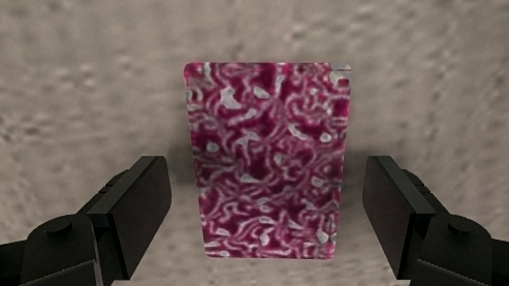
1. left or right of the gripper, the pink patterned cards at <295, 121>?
right
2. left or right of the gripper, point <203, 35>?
left
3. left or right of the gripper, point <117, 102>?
left
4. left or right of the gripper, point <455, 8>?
right
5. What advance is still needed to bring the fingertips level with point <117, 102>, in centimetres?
0.7
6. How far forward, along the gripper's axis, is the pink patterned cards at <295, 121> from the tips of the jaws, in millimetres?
6
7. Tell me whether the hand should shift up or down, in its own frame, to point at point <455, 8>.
up
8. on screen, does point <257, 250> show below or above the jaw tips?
below
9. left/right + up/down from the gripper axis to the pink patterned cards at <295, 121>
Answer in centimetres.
1.1 to the right, 2.0 up
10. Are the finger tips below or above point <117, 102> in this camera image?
below
